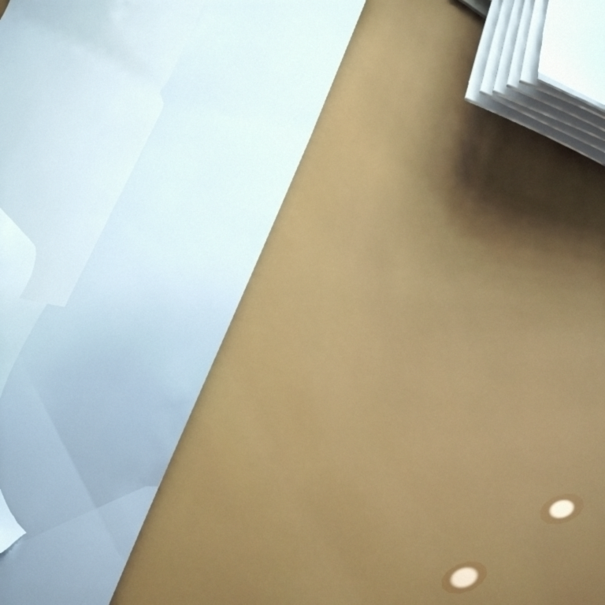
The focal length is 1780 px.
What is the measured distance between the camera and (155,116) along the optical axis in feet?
1.507

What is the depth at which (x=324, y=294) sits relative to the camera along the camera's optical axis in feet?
1.432

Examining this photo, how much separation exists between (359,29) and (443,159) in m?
0.047

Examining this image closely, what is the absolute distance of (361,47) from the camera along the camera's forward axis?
47.9cm

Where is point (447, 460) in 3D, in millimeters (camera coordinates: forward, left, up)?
(415, -34, -37)

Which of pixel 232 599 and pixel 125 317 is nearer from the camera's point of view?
pixel 232 599

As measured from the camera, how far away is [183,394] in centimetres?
41.4

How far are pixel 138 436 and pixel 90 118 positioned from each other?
93 mm

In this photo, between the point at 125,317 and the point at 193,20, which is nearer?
the point at 125,317

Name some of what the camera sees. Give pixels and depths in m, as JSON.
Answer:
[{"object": "paper sheet", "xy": [257, 120], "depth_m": 0.459}]

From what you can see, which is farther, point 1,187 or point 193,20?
point 193,20

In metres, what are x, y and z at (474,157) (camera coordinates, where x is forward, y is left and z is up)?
(0.463, -0.045, 0.038)

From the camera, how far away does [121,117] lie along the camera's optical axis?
0.458 meters

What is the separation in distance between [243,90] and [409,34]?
0.051 meters

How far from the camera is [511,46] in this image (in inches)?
17.62

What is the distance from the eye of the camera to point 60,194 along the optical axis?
0.444m

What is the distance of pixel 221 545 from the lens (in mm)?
399

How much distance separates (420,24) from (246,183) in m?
0.075
